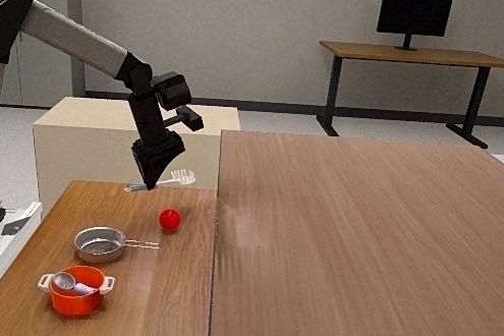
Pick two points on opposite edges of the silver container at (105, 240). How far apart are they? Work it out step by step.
Real size ≈ 16.5 cm
Edge pixels: (75, 244), (160, 244)
Apparent size = 160 − 75 = 85 px
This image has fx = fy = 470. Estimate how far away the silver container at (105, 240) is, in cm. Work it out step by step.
Depth = focal length × real size ÷ apparent size = 470 × 16.5 ÷ 85 = 91.2 cm
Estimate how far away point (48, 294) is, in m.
0.78
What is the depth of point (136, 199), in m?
1.13
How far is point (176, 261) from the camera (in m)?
0.90
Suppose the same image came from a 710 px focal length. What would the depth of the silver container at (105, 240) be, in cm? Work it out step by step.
Depth = focal length × real size ÷ apparent size = 710 × 16.5 ÷ 85 = 137.8 cm
